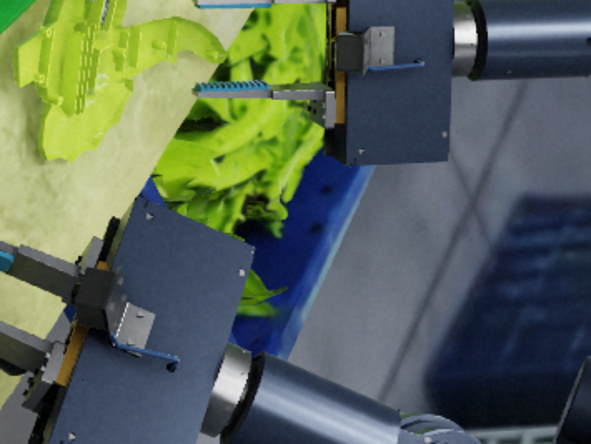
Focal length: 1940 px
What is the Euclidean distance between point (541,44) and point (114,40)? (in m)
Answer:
0.29 m
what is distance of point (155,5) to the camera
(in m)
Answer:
1.32 m
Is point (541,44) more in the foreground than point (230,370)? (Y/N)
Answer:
N
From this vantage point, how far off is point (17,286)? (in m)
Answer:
1.16 m
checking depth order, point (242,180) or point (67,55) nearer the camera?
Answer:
point (67,55)
